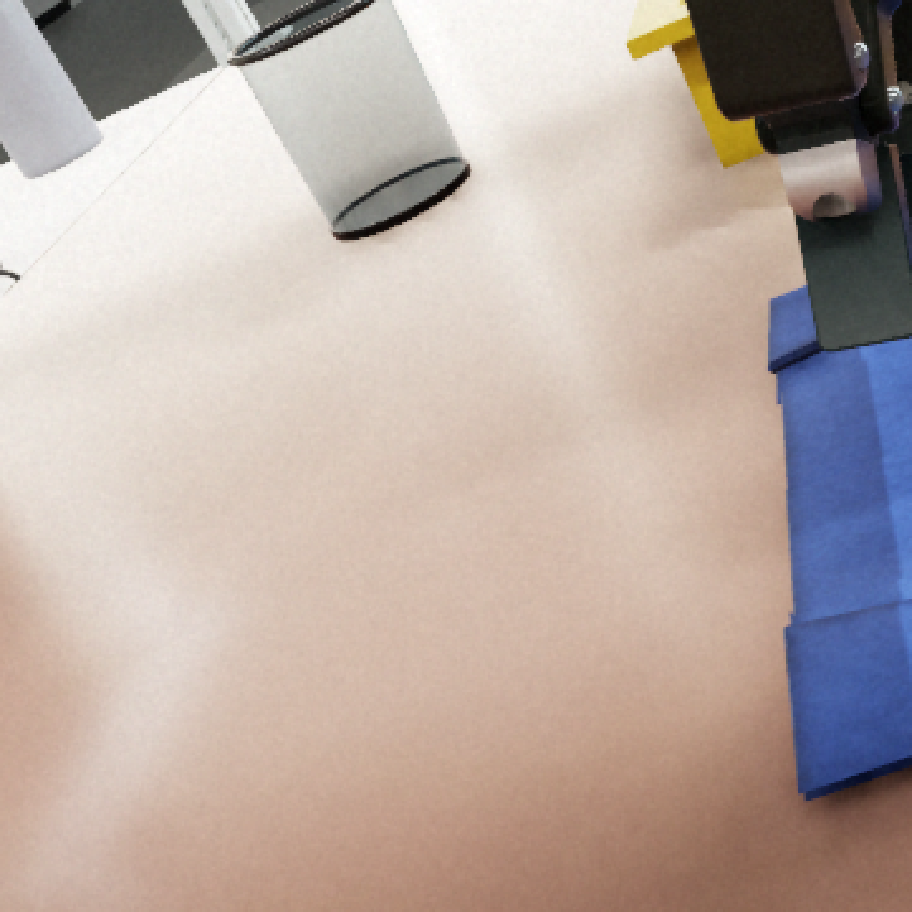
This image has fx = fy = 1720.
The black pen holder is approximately 78 mm in width.
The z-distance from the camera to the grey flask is 1505 mm.
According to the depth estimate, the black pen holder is 819 mm from the camera.
